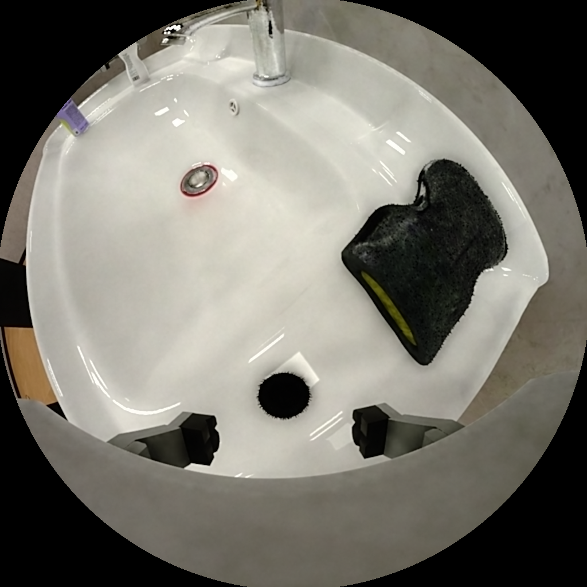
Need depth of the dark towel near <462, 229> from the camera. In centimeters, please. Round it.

About 11 centimeters.

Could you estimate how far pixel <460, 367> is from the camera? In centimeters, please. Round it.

Approximately 11 centimeters.

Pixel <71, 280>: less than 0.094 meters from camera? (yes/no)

no

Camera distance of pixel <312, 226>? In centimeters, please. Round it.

Pixel <312, 226> sits about 21 centimeters away.

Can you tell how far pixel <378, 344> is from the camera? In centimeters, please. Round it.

Roughly 14 centimeters from the viewpoint.

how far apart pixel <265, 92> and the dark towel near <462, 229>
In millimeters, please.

Approximately 269 millimeters.

